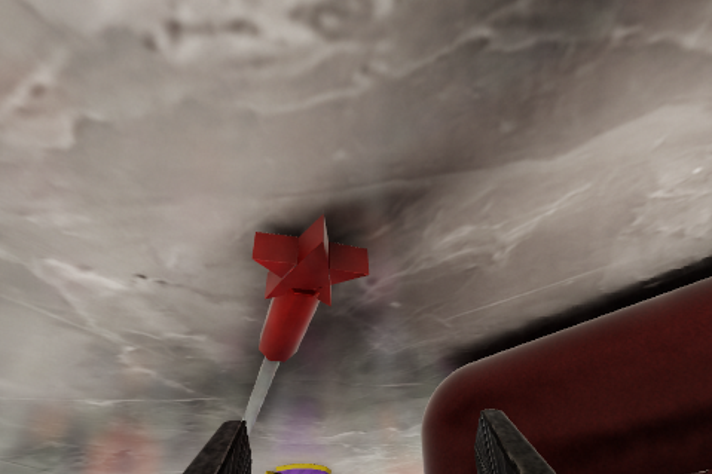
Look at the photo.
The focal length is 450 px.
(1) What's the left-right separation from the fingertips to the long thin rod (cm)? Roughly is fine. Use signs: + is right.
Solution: -2
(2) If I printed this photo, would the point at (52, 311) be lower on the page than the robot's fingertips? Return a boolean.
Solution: False
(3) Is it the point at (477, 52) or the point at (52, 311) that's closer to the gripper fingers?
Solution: point at (477, 52)
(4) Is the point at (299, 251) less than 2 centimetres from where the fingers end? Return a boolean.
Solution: False
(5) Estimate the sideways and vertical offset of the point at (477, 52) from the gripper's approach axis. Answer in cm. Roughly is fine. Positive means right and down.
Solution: [3, -7]
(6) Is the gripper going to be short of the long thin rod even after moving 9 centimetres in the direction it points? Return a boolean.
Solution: False
